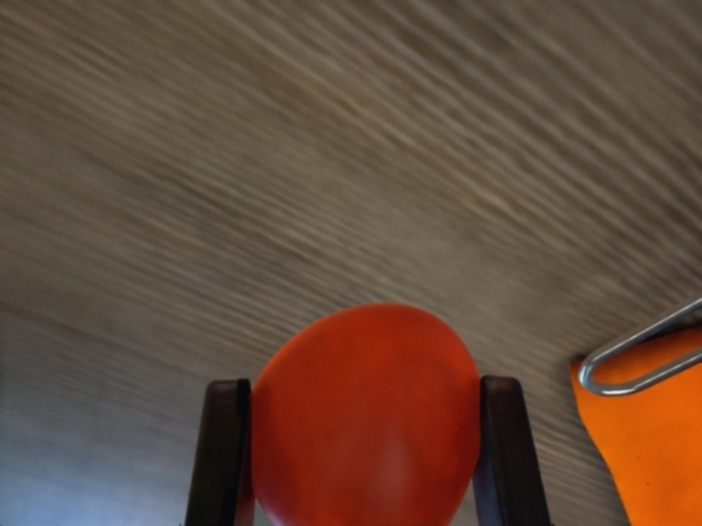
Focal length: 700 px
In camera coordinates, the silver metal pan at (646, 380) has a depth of 18.6 cm.
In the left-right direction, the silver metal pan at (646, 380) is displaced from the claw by 7.6 cm to the right.
